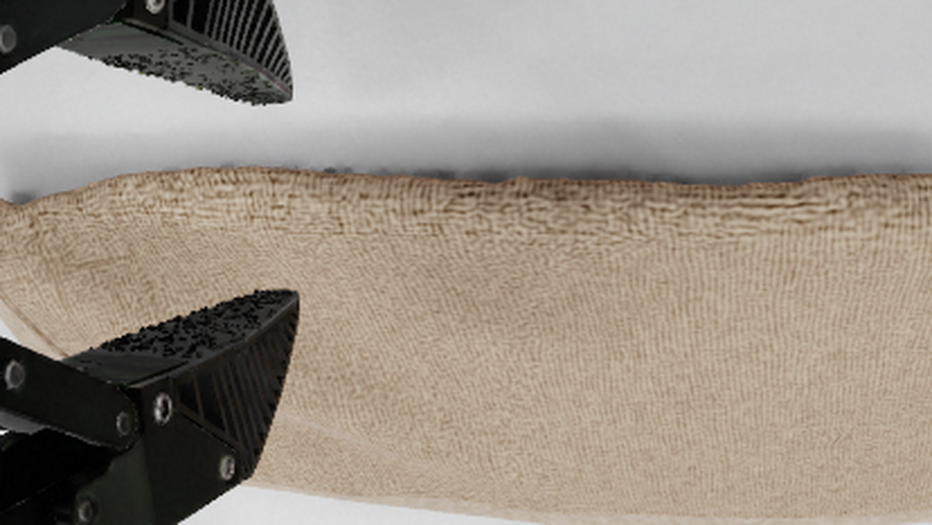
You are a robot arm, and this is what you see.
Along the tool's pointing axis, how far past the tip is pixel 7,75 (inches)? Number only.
0.5
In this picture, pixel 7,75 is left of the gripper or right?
left
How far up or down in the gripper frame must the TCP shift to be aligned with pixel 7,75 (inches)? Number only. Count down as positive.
-1.5
